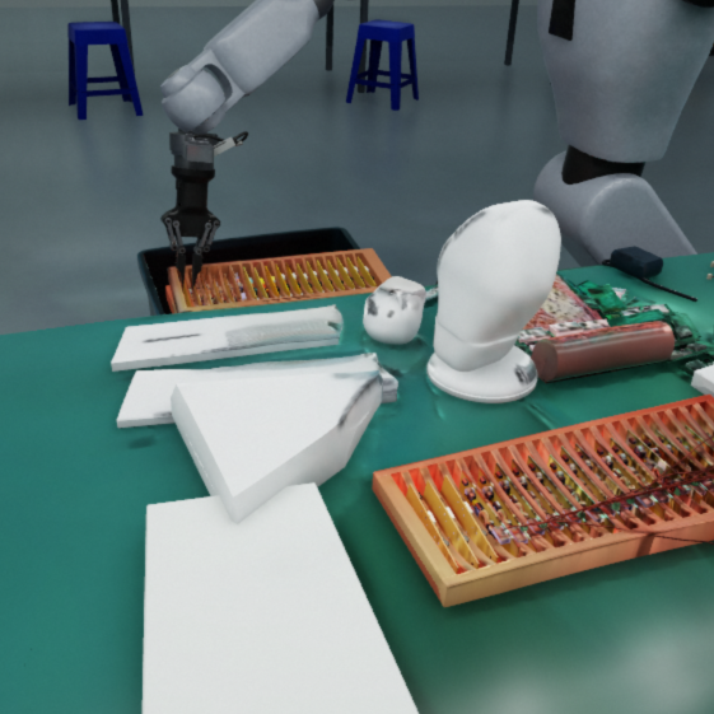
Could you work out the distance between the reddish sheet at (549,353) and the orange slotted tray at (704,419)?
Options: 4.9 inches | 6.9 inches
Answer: 6.9 inches
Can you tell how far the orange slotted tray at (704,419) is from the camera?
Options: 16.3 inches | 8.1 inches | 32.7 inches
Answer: 32.7 inches
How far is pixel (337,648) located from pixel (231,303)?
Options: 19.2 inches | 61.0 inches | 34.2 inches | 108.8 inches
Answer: 34.2 inches
